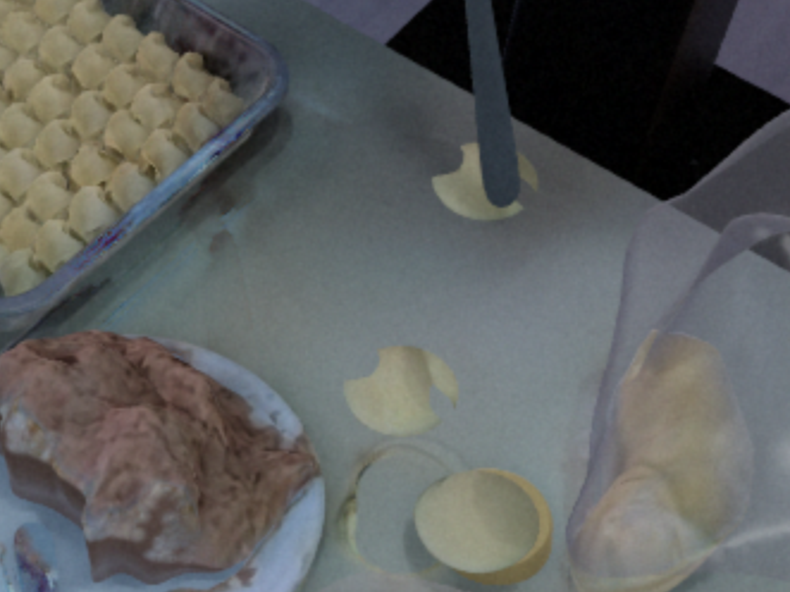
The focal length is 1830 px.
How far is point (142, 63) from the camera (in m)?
1.221
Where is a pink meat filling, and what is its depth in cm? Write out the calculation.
Position in the image: (72, 421)
Edges: (15, 346), (247, 558)
Apparent size = √((247 − 15)² + (558 − 346)²) = 314 px
Actual size ≈ 17.9 cm
Distance = focal length × actual size ÷ apparent size = 1830 × 17.9 ÷ 314 = 104.3 cm
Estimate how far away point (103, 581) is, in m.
1.044
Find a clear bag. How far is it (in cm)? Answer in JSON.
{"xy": [764, 335], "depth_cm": 101.0}
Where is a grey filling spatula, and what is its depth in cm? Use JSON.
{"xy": [504, 163], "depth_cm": 116.2}
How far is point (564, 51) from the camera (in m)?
1.474
